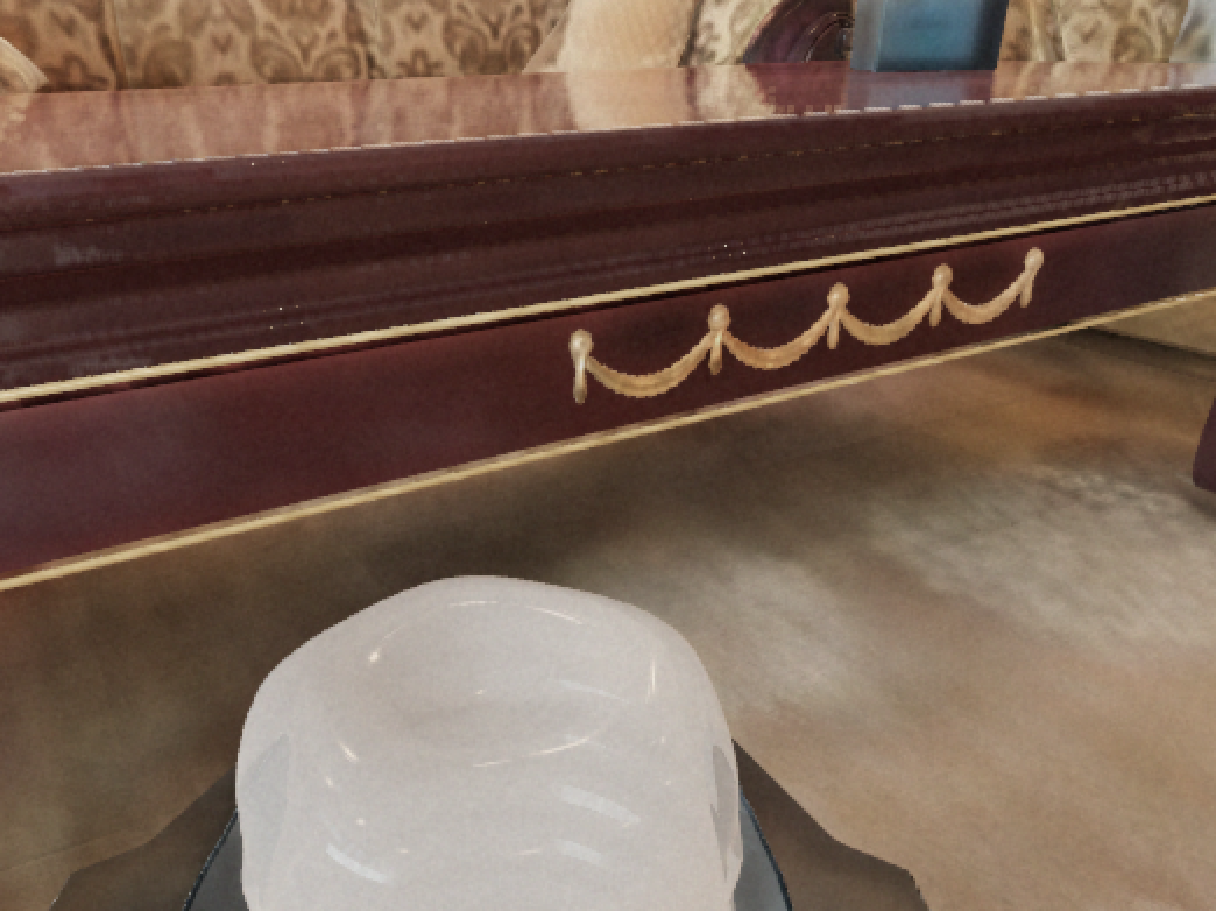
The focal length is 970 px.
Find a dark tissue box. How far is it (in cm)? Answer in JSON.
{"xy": [937, 36], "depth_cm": 112.6}
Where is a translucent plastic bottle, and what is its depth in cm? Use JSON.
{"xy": [420, 804], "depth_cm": 8.5}
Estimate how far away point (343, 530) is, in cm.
123.4
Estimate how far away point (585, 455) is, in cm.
143.7
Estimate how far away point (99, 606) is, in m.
1.077
